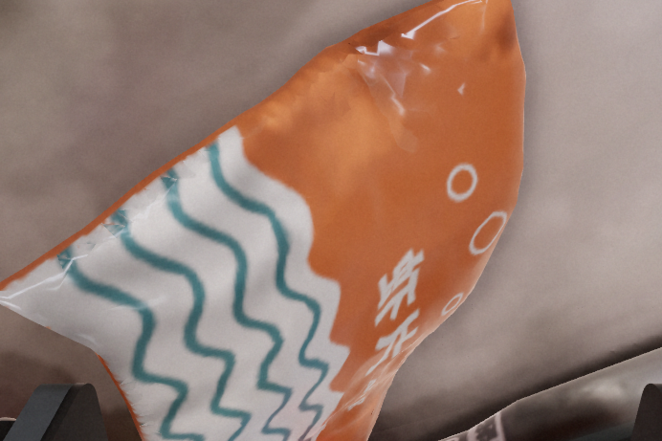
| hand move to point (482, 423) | 1.1 inches right, 1.6 inches down, 1.3 inches forward |
